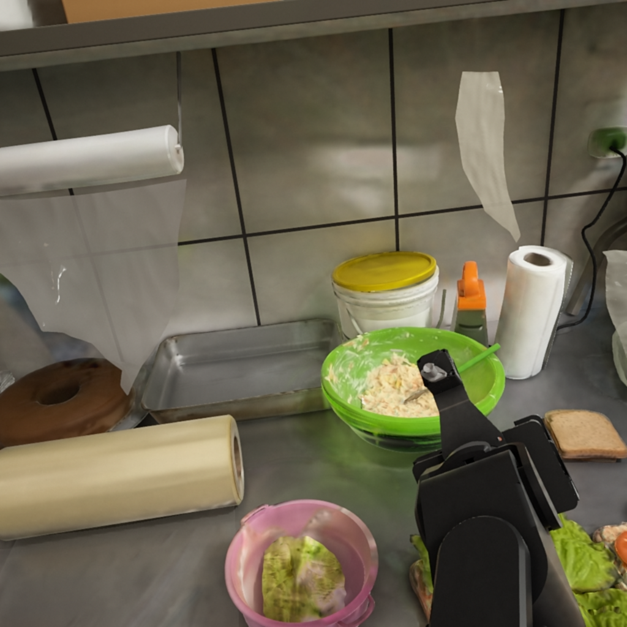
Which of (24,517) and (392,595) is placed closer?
(392,595)

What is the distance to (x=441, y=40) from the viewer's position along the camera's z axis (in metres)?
0.892

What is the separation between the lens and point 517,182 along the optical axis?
3.305 ft

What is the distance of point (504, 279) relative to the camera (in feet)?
3.587

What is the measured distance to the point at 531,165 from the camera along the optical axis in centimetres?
99.6

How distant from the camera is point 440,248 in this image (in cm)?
105.2

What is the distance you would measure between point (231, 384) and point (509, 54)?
77.3cm

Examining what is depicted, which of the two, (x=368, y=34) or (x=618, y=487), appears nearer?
(x=618, y=487)

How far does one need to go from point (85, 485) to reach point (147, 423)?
0.267 meters

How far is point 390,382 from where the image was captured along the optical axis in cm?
87.8

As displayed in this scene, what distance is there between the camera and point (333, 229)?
3.336 ft

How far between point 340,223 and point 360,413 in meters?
0.440

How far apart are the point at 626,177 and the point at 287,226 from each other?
0.666m

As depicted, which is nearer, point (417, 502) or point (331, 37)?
point (417, 502)

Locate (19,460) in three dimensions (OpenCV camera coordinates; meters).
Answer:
(-0.376, 0.188, 0.672)

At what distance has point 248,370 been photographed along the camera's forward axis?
1043 millimetres

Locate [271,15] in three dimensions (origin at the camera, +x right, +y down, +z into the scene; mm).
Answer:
(-43, -304, 534)
